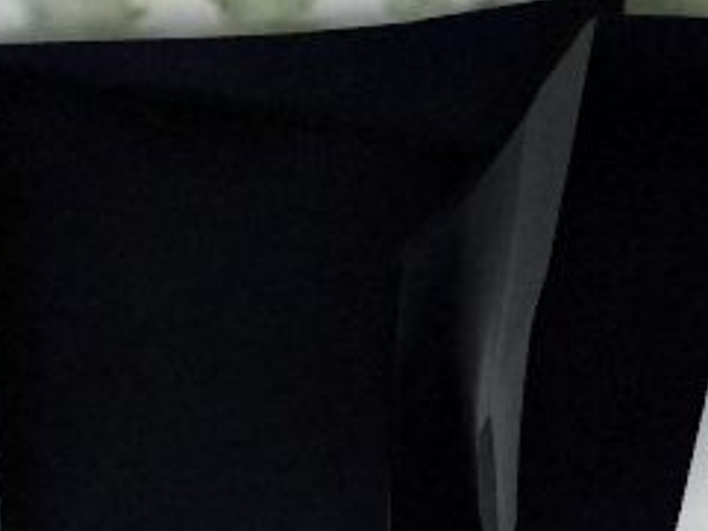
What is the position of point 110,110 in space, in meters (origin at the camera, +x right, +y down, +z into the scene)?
(-0.037, -0.024, 0.173)

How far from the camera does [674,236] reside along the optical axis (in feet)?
0.59

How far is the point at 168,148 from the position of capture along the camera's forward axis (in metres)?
0.17

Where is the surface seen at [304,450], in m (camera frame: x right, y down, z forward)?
(-0.009, 0.033, 0.198)

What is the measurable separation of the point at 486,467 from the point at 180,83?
7.7 centimetres

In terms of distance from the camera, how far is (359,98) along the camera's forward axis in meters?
0.17

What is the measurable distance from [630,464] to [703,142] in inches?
2.31

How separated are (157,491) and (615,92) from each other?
106 millimetres

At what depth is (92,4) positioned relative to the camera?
178 mm

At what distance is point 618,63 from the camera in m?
0.16

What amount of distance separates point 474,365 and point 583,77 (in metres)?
0.07

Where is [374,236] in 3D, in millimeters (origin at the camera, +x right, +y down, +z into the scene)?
(3, -5, 180)

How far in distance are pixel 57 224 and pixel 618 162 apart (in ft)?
0.29

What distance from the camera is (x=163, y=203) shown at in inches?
7.03

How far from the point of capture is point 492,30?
169mm

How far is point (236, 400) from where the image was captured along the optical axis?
7.62 inches

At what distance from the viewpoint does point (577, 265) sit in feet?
0.58
